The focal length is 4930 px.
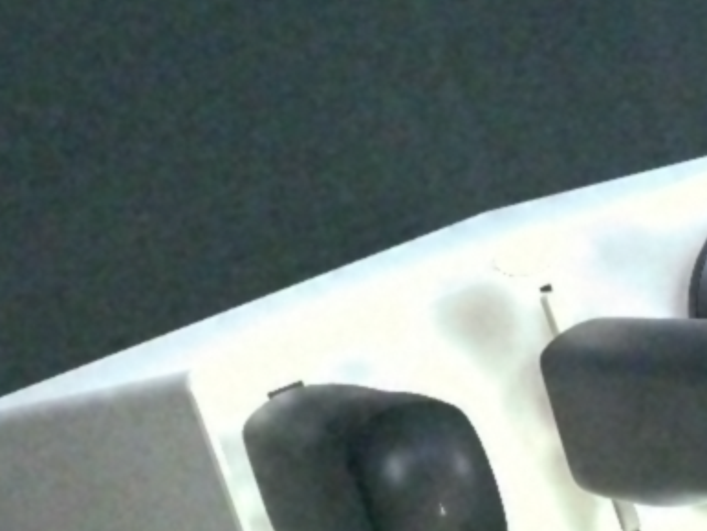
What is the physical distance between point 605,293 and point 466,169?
16.9 cm

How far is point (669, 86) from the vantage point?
64.0 cm

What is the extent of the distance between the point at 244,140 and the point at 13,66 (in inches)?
1.26

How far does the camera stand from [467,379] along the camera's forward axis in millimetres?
460

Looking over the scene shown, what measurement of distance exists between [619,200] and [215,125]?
164mm

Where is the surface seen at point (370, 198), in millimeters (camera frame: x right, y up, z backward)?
(2, 9, -629)

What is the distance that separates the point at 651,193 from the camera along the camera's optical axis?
468 millimetres

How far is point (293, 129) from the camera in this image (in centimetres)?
63.5

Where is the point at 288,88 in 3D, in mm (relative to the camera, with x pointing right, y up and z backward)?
(-8, 23, -638)

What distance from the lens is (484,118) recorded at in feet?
2.088

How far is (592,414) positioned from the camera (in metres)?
0.450

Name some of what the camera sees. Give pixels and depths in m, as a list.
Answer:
- kitchen knife [403,509]: 0.394 m

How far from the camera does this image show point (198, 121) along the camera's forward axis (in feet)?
2.084

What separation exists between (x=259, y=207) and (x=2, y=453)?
0.094m

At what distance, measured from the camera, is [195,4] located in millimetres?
645
